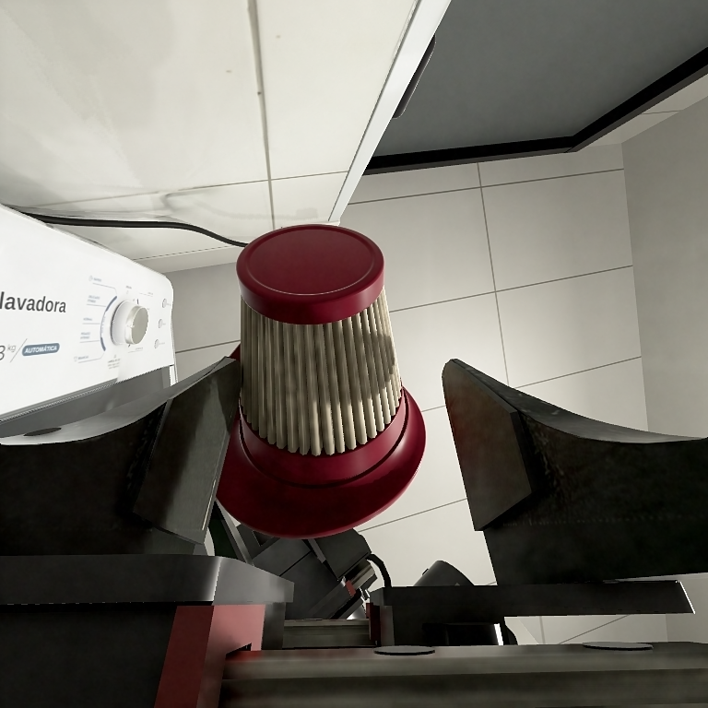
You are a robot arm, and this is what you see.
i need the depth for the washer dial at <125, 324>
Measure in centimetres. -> Approximately 44.7 cm.
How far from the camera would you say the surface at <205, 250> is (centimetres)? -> Approximately 73.9 cm.
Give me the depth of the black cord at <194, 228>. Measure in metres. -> Approximately 0.515 m.
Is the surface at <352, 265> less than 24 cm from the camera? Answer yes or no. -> Yes.
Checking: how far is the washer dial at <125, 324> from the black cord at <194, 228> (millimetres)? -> Approximately 173 mm.
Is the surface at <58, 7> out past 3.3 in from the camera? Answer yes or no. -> Yes.
